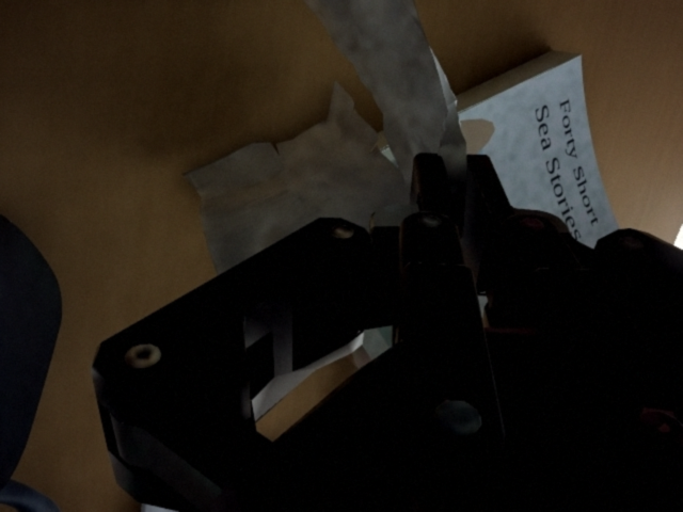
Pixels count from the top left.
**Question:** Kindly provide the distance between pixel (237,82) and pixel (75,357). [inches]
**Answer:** 6.6 in.

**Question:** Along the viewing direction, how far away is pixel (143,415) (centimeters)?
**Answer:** 8.8 cm.

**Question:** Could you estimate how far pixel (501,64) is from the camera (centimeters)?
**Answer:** 38.6 cm.

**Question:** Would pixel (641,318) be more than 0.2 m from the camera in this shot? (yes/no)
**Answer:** No.

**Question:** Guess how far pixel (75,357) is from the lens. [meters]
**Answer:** 0.332 m.

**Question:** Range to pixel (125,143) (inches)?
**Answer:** 12.0 in.

